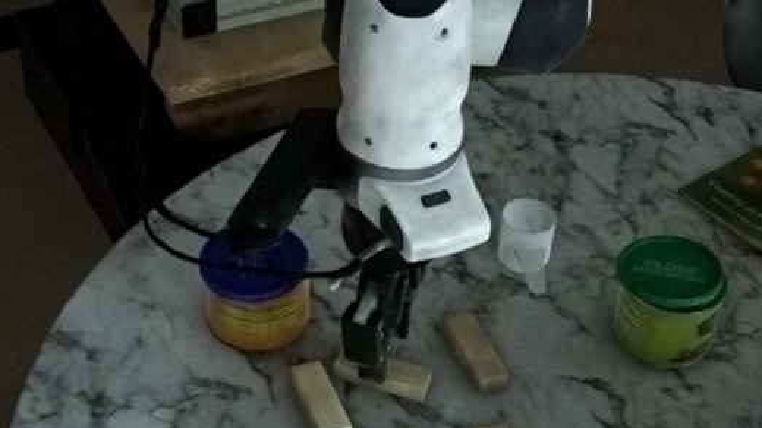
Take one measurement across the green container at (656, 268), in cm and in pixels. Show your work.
Physical span: about 8.5 cm
Opposite edges: (617, 262), (722, 279)
Apparent span = sqrt((722 - 617)^2 + (279 - 262)^2) = 106 px
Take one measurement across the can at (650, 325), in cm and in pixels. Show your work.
Physical span: about 9.0 cm
Opposite edges: (611, 330), (717, 319)
Apparent span = sqrt((717 - 611)^2 + (330 - 319)^2) = 107 px
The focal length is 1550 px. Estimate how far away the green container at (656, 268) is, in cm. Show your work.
Distance from the camera = focal length * physical span / apparent span = 1550 * 8.5 / 106 = 124.3 cm
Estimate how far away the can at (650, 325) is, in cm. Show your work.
Distance from the camera = focal length * physical span / apparent span = 1550 * 9.0 / 107 = 130.4 cm
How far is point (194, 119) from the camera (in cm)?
159.0
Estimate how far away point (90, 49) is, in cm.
236.8
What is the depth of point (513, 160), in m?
1.447
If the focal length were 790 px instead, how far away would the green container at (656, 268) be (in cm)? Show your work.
Distance from the camera = focal length * physical span / apparent span = 790 * 8.5 / 106 = 63.3 cm
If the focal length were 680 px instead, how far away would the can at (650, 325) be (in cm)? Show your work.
Distance from the camera = focal length * physical span / apparent span = 680 * 9.0 / 107 = 57.2 cm
